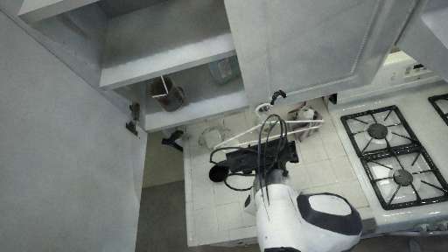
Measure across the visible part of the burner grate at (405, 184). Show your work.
Actual size ≈ 23.7 cm
Edges: (399, 150), (410, 207)
Size in pixels = √((410 − 399)² + (207 − 150)²) = 58 px
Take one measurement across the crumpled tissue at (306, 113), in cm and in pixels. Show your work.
Actual size ≈ 7.2 cm
Edges: (297, 113), (314, 113)
Size in pixels = 314 − 297 = 17 px
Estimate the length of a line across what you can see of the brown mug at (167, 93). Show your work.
Actual size ≈ 11.8 cm
Edges: (154, 80), (180, 106)
Size in pixels = √((180 − 154)² + (106 − 80)²) = 37 px
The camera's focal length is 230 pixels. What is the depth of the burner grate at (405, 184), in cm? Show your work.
Distance from the camera = focal length × actual size ÷ size in pixels = 230 × 23.7 ÷ 58 = 94.0 cm
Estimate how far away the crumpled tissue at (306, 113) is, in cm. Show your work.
Distance from the camera = focal length × actual size ÷ size in pixels = 230 × 7.2 ÷ 17 = 97.4 cm
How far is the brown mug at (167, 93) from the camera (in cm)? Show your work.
Distance from the camera = focal length × actual size ÷ size in pixels = 230 × 11.8 ÷ 37 = 73.4 cm
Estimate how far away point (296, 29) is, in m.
0.471
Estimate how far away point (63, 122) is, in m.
0.461
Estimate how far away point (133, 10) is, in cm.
70.6
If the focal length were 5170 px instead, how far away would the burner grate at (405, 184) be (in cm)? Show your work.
Distance from the camera = focal length × actual size ÷ size in pixels = 5170 × 23.7 ÷ 58 = 2112.6 cm
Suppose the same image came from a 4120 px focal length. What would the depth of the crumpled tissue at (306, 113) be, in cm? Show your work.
Distance from the camera = focal length × actual size ÷ size in pixels = 4120 × 7.2 ÷ 17 = 1744.9 cm
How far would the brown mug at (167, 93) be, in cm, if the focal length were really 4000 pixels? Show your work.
Distance from the camera = focal length × actual size ÷ size in pixels = 4000 × 11.8 ÷ 37 = 1275.7 cm
